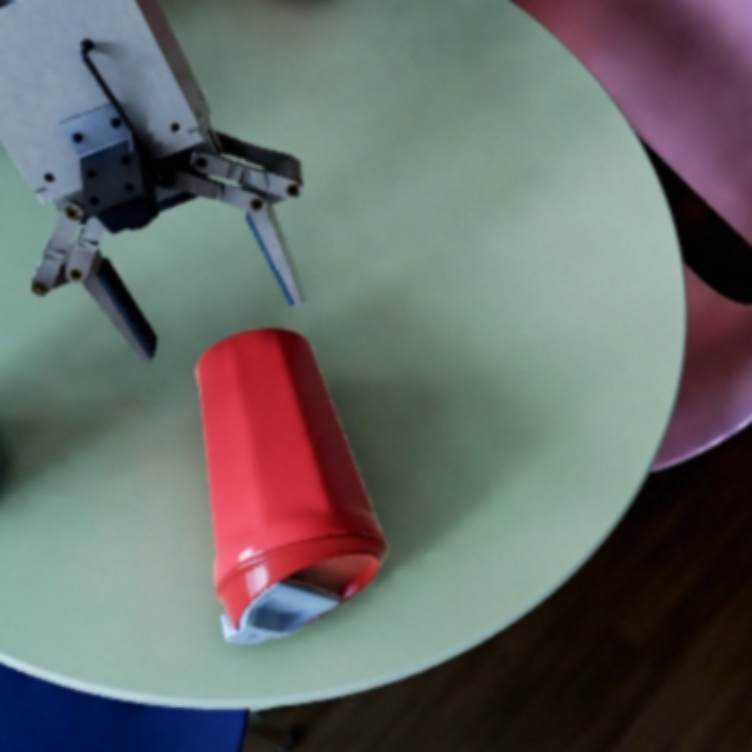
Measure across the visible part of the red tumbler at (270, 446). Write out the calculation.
Actual size ~ 7.1 cm
Endpoints: (207, 463), (343, 428)
Size in the image = sqrt((343 - 207)**2 + (463 - 428)**2) = 140 px
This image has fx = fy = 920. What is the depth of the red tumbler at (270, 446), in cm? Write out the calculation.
Distance from the camera = focal length * actual size / size in the image = 920 * 7.1 / 140 = 46.7 cm
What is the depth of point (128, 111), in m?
0.40
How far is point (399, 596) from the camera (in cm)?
50.3
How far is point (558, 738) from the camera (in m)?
1.13
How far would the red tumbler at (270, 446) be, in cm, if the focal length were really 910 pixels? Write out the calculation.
Distance from the camera = focal length * actual size / size in the image = 910 * 7.1 / 140 = 46.1 cm
